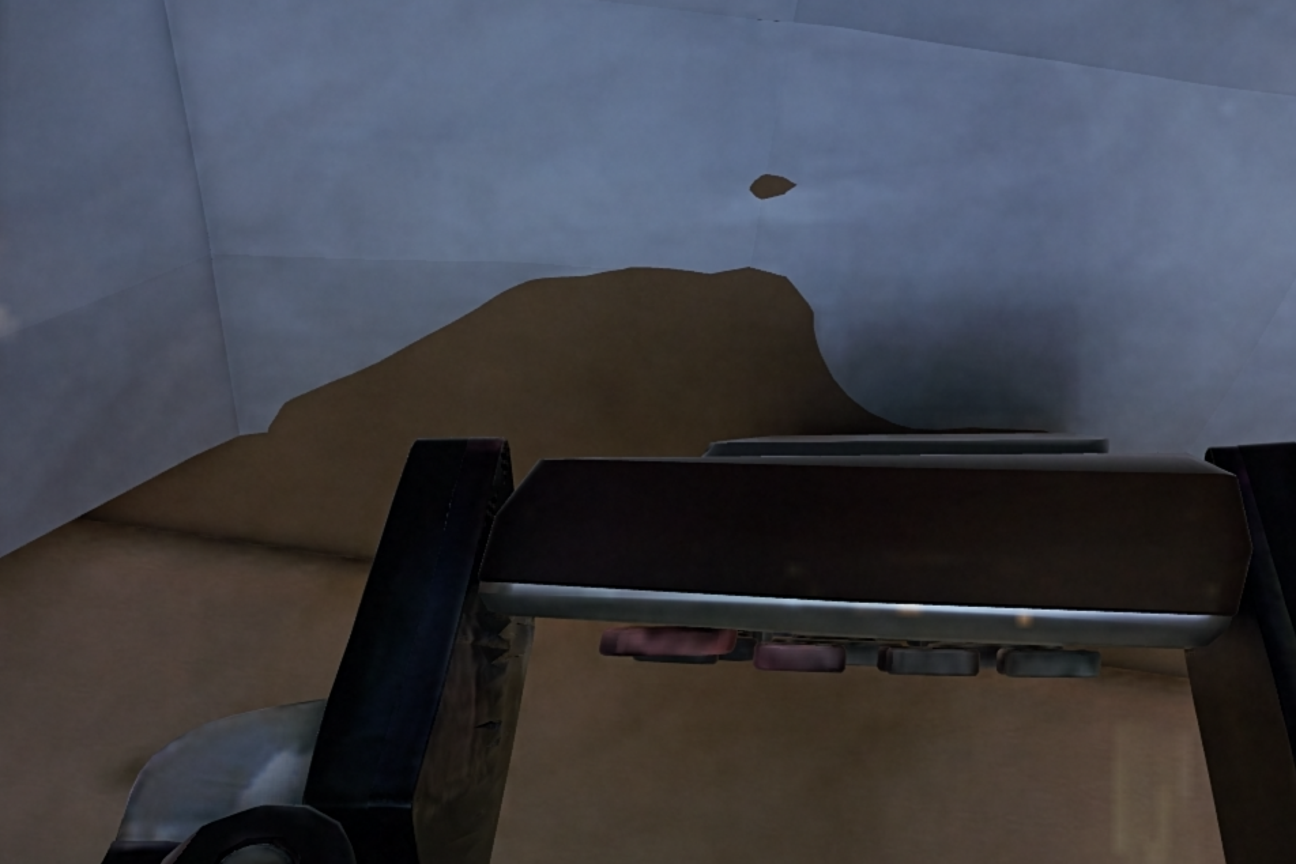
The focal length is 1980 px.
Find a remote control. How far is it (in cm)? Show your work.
Position in the image: (1002, 528)
Endpoints: (483, 555), (1251, 555)
Size in pixels = 1251 − 483 = 768 px
Actual size ≈ 5.0 cm
Distance = focal length × actual size ÷ size in pixels = 1980 × 5.0 ÷ 768 = 12.9 cm
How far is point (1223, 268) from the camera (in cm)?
25.7
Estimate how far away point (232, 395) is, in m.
0.294
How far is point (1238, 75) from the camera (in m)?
0.226
